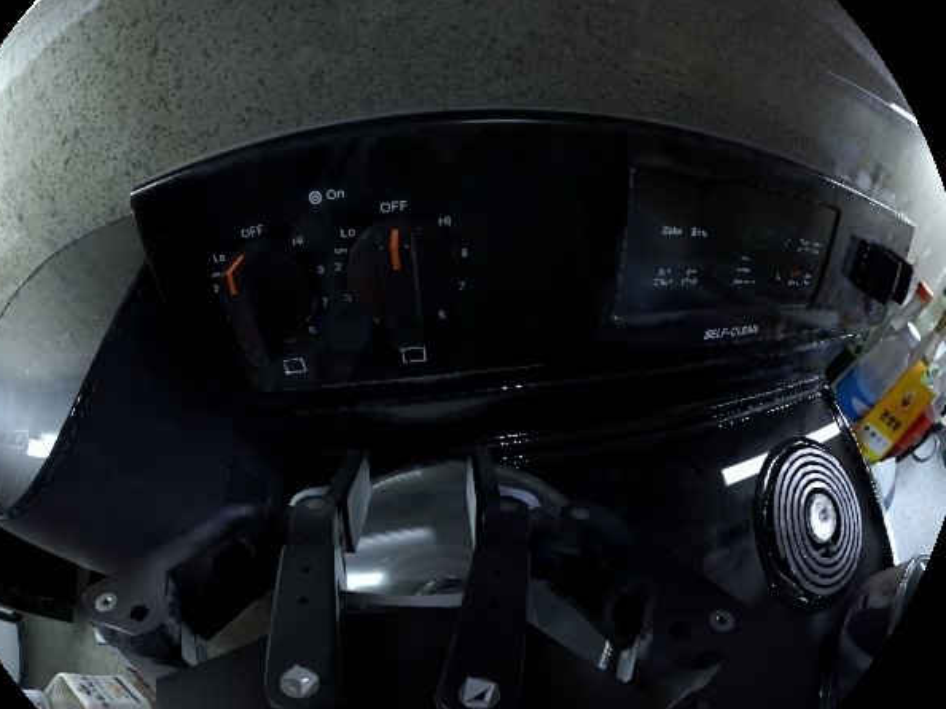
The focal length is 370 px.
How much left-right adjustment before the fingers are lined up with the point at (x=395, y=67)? That's 20 mm left.
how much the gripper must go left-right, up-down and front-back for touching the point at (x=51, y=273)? 333 mm left, 104 mm up and 74 mm forward, relative to the hand.
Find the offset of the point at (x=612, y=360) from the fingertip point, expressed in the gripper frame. Approximately 124 mm right, 23 mm up and 95 mm forward.
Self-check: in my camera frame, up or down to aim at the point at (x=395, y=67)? Up, in the image.
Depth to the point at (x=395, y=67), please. Approximately 194 mm.
